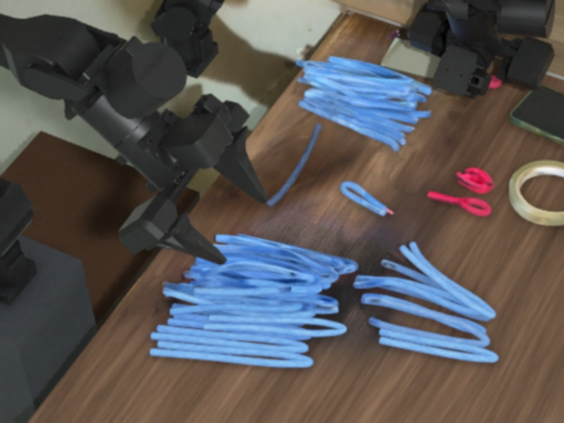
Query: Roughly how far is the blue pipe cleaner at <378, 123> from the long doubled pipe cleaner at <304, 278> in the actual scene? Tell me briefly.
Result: 30 centimeters
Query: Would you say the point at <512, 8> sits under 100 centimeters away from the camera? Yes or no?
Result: no
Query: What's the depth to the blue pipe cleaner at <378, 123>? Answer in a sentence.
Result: Its depth is about 201 centimeters.
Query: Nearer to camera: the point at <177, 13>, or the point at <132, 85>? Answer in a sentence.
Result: The point at <132, 85> is closest.
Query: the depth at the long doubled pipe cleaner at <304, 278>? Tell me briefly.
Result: Close to 181 centimeters.
